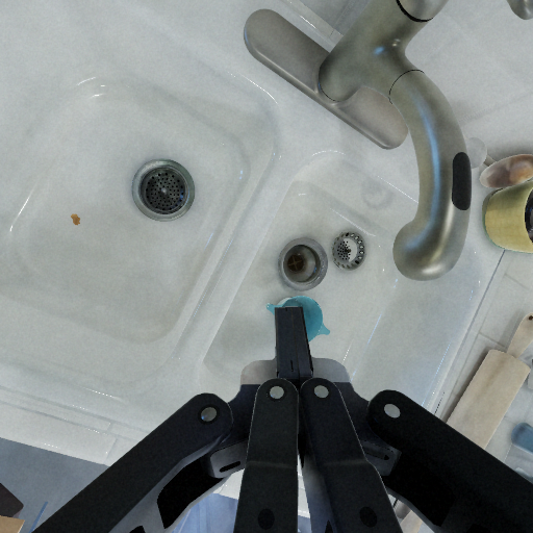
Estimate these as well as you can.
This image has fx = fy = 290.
### If you want to line up with the faucet at pixel (363, 43), is it a left or a right move?
right

### If you want to line up with the spot at pixel (362, 89), is it a left or a right move?
right

### If you want to line up with the spot at pixel (309, 96), is it a left or a right move?
right

### If you want to line up with the spot at pixel (450, 209), is it a left or a right move?
right

### How much farther forward along the tool axis is the faucet at pixel (363, 43) than the fingertips? Measure in mm. Number only.
255

